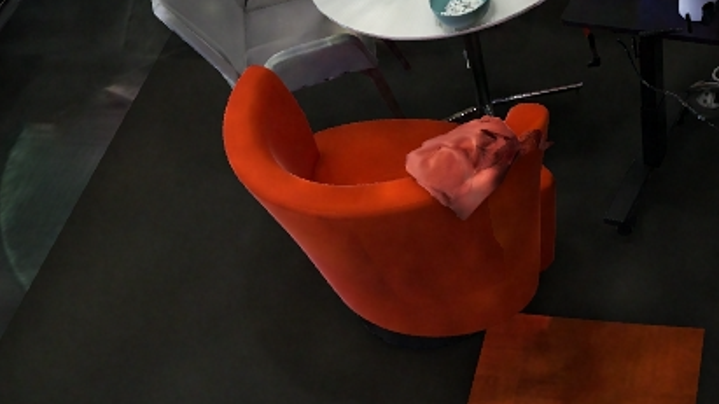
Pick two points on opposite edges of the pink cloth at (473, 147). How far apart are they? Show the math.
Physical size ≈ 18.1 cm
Edge pixels: (455, 127), (502, 181)
Apparent size = √((502 − 455)² + (181 − 127)²) = 72 px
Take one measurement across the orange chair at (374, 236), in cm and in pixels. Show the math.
Physical size ≈ 60.4 cm
Edge pixels: (353, 309), (409, 119)
Apparent size = √((409 − 353)² + (309 − 119)²) = 198 px
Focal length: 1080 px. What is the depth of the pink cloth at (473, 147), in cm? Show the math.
Distance = focal length × physical size / apparent size = 1080 × 18.1 / 72 = 271.5 cm
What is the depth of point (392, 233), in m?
2.689
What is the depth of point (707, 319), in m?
3.110
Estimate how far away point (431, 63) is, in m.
4.103
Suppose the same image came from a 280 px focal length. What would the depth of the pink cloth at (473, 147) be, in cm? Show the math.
Distance = focal length × physical size / apparent size = 280 × 18.1 / 72 = 70.4 cm
